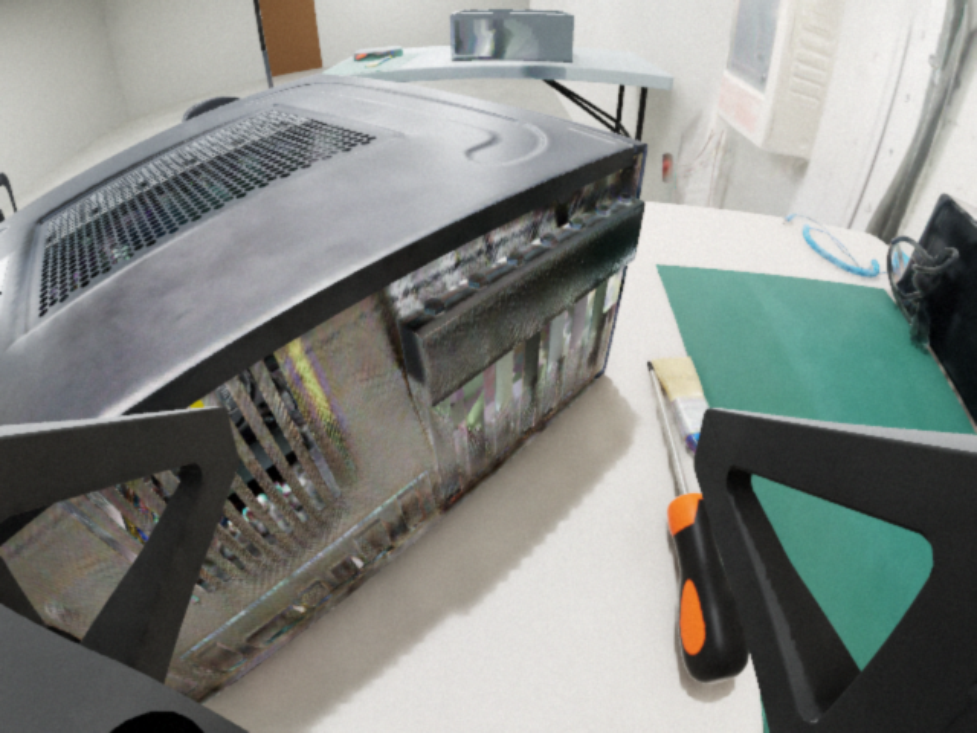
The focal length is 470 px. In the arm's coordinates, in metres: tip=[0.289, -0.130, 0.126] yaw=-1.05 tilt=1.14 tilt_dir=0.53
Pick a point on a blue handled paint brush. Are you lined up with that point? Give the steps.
Blue handled paint brush: pixel (675, 377)
Spot straight below the gripper: (482, 629)
Error right in the image ~ 0.135 m
Error up in the image ~ 0.160 m
Image right, in the arm's axes = (cos(yaw), sin(yaw)) = (cos(-1.05), sin(-1.05)) = (0.498, -0.867)
Image up, in the arm's axes = (-sin(yaw), cos(yaw)) = (0.867, 0.498)
Move = error right * image right + error up * image up = 0.135 * (0.498, -0.867) + 0.160 * (0.867, 0.498) = (0.206, -0.037) m
Target = tip + move = (0.289, -0.130) + (0.206, -0.037) = (0.495, -0.167) m
Length of the move = sqrt(0.206**2 + (-0.037)**2) = 0.209 m
Lined up (within 0.02 m)? 0.209 >= 0.02, so no
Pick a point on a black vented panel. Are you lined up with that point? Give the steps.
Black vented panel: pixel (301, 246)
Spot straight below the gripper: (482, 629)
Error right in the image ~ -0.053 m
Error up in the image ~ 0.070 m
Image right, in the arm's axes = (cos(yaw), sin(yaw)) = (cos(-1.05), sin(-1.05)) = (0.498, -0.867)
Image up, in the arm's axes = (-sin(yaw), cos(yaw)) = (0.867, 0.498)
Move = error right * image right + error up * image up = -0.053 * (0.498, -0.867) + 0.070 * (0.867, 0.498) = (0.034, 0.081) m
Target = tip + move = (0.289, -0.130) + (0.034, 0.081) = (0.323, -0.049) m
Length of the move = sqrt(0.034**2 + 0.081**2) = 0.088 m
Lined up (within 0.02 m)? 0.088 >= 0.02, so no
